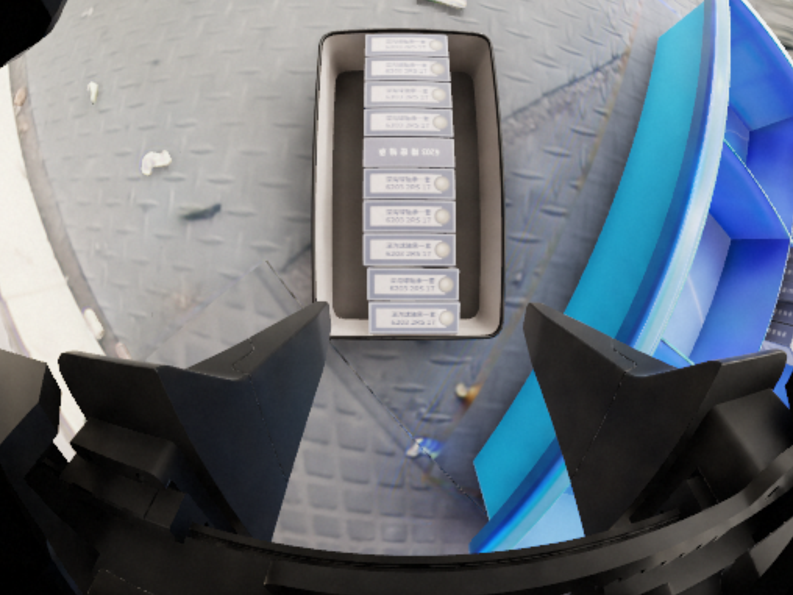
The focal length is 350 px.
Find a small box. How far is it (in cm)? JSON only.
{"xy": [398, 280], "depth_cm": 16.7}
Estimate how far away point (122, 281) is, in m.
0.218
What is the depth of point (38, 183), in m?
0.206
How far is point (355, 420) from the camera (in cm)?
21.5
